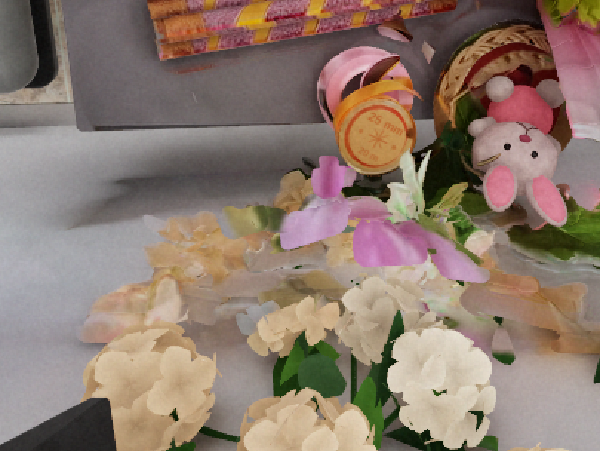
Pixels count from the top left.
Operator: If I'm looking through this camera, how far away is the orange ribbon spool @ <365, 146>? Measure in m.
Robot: About 0.462 m.
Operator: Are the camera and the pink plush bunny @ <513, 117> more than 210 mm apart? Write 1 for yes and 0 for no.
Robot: 1
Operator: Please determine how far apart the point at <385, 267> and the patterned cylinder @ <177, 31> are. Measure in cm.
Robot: About 22.4 cm.
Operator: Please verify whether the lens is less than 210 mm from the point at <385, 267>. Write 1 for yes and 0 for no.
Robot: 0
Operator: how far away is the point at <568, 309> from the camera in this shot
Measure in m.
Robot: About 0.351 m.
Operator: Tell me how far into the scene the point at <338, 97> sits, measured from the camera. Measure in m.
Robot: About 0.465 m.
